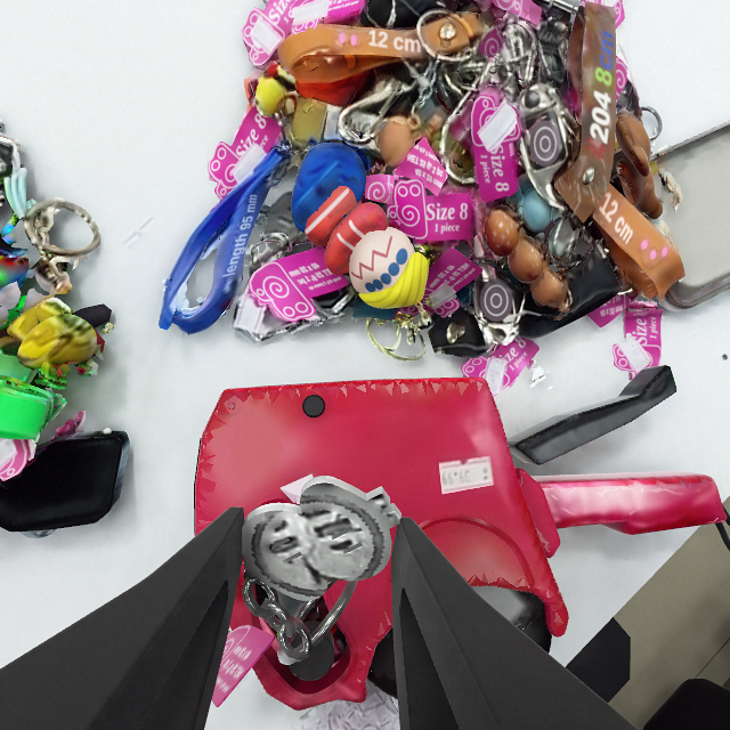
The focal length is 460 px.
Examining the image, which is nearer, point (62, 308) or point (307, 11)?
point (62, 308)

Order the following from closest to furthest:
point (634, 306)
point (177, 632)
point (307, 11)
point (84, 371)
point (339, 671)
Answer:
point (177, 632)
point (339, 671)
point (84, 371)
point (307, 11)
point (634, 306)

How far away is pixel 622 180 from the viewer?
22.3 centimetres

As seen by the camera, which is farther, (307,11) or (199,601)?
(307,11)

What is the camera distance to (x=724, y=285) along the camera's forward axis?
0.253 meters

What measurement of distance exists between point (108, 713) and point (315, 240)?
0.603 feet

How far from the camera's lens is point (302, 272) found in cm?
21.7

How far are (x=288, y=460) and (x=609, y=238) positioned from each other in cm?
18.6

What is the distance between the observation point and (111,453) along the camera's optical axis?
215 millimetres

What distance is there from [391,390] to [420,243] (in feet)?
0.250

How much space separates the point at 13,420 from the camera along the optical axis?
0.169m

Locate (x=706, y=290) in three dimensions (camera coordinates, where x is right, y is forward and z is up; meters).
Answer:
(0.192, 0.262, 0.042)

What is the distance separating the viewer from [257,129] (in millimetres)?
235

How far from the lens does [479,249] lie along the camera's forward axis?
0.214 metres

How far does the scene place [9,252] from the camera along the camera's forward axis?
0.207 m

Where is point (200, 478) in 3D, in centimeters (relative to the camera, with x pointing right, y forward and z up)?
(-6.3, 17.9, -4.4)
